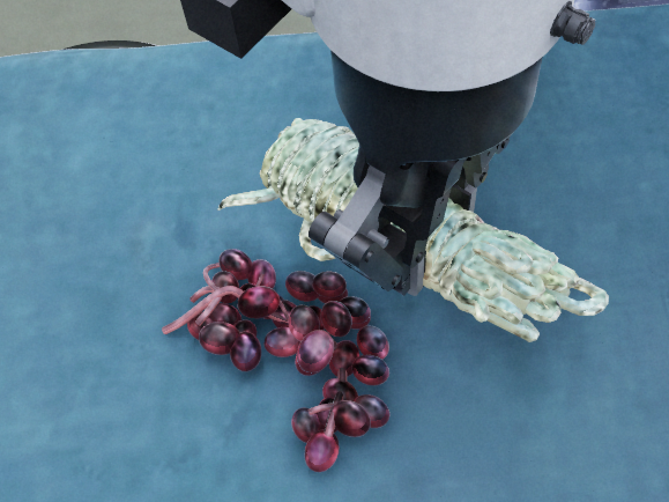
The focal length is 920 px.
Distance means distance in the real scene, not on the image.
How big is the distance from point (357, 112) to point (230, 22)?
5.3 centimetres

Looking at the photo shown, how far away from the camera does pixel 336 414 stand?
1.563 feet

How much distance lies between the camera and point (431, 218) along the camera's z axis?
0.371 m

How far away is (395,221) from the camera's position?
15.23 inches

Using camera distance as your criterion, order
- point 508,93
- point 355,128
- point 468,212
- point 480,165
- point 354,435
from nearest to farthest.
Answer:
point 508,93
point 355,128
point 480,165
point 468,212
point 354,435

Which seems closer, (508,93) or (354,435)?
(508,93)

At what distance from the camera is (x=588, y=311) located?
0.434 m

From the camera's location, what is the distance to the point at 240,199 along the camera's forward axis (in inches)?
18.58

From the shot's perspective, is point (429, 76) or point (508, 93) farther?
point (508, 93)

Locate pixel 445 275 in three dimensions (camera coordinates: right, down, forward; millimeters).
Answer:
(51, 12, 423)

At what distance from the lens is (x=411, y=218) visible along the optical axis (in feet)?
1.253

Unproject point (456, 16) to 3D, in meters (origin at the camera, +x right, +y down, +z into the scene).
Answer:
(0.034, -0.064, 0.253)

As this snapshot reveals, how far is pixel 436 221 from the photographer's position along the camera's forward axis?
0.378m

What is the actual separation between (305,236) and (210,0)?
0.171 metres

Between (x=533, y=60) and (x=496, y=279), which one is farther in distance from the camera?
(x=496, y=279)

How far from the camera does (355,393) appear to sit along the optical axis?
49.1 centimetres

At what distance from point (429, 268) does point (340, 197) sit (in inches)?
2.22

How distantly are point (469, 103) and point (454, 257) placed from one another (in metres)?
0.134

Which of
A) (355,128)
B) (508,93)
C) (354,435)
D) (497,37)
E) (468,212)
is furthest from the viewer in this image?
(354,435)

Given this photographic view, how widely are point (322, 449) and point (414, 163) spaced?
0.193 meters

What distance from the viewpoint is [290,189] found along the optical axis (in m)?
0.456

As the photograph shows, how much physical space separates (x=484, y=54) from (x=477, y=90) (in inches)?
1.00

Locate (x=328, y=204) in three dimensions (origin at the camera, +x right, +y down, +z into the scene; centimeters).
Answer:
(-0.3, -2.3, 44.8)
